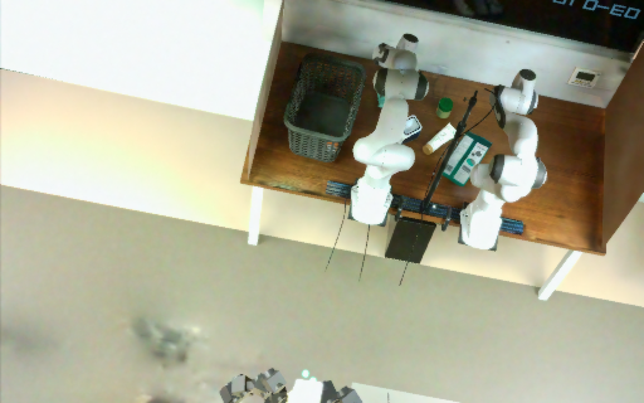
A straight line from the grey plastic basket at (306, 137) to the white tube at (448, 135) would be 2.4 feet long.
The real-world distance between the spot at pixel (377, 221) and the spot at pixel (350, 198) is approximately 0.6 feet.
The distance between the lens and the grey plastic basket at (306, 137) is 14.0 feet.
